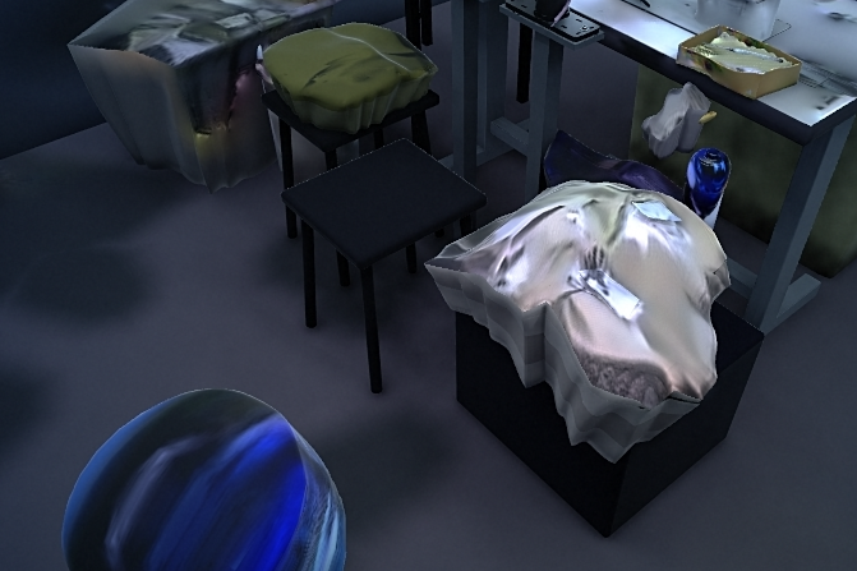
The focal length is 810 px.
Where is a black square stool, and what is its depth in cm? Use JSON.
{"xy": [351, 219], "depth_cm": 168.2}
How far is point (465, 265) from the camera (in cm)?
145.7
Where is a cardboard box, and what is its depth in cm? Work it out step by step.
Location: (758, 88)
Endpoints: (691, 38), (790, 86)
Apparent size = √((790 - 691)² + (86 - 38)²) = 110 px
Real size ≈ 20.0 cm
Depth = focal length × real size / apparent size = 810 × 20.0 / 110 = 147.3 cm
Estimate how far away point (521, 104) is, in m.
2.790
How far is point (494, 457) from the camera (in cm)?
177.7
